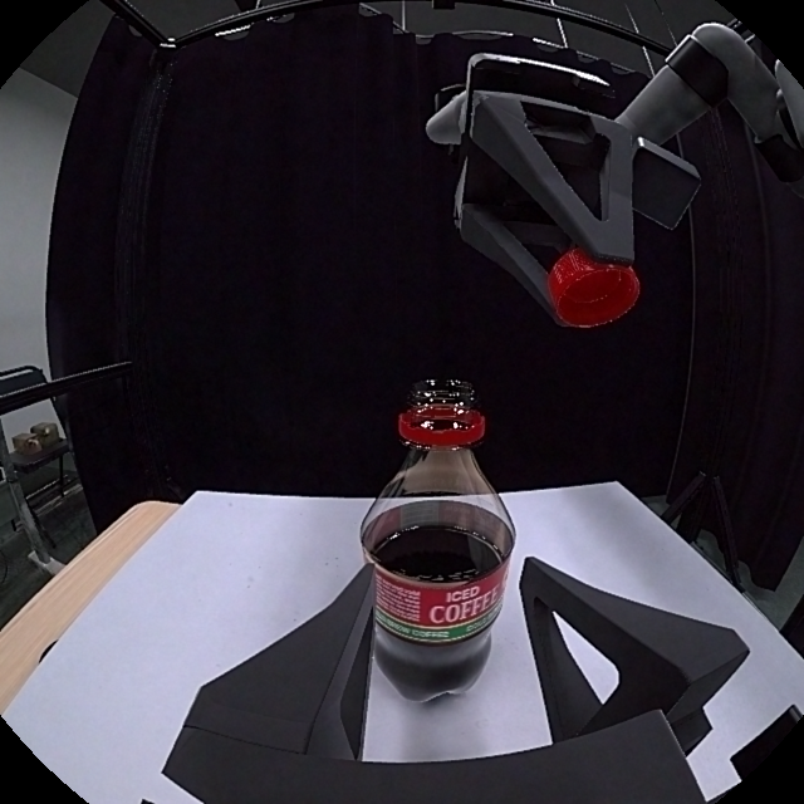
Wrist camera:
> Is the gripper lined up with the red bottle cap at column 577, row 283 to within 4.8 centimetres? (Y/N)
N
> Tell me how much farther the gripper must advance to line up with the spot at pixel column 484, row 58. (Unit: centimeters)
around 3.0 centimetres
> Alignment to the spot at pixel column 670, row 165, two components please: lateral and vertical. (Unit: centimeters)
right by 12.7 centimetres / up by 17.6 centimetres
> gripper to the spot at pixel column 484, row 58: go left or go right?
right
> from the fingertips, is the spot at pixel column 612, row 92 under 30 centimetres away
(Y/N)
Y
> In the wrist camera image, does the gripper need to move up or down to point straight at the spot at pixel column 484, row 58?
up
